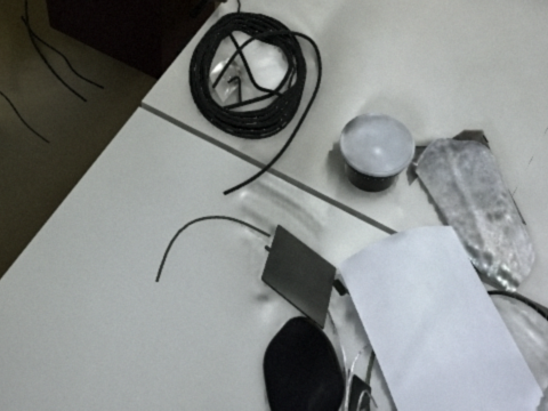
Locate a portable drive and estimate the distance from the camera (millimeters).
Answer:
(305, 288), 1625 millimeters

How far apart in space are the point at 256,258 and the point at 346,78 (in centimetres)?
38.1

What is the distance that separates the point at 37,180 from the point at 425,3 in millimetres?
1058

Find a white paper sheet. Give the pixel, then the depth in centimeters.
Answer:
(434, 297), 161.4 centimeters

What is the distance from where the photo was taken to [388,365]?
1552 millimetres

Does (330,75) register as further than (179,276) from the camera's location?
Yes

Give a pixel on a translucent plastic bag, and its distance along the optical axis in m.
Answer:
(496, 244), 1.678 m

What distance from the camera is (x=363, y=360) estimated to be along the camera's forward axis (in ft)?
5.177

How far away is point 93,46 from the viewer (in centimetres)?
274.9

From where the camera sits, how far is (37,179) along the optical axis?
256.2 cm

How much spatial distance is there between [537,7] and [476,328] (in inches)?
26.26

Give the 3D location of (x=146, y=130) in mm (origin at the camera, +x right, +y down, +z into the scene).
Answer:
(-202, -119, 1767)

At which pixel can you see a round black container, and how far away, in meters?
(364, 148), 1.673 meters

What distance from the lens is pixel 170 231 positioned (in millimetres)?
1671

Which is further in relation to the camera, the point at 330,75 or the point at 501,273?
the point at 330,75

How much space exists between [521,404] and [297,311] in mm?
344

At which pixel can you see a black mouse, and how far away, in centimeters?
(303, 369), 153.4 centimeters

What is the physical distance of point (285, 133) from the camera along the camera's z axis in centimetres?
178.2

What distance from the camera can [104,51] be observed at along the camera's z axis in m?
2.743

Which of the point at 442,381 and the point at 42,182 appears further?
the point at 42,182

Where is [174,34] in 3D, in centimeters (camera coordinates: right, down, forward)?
(-23.7, -40.5, 263.8)

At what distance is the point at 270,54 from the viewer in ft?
6.126
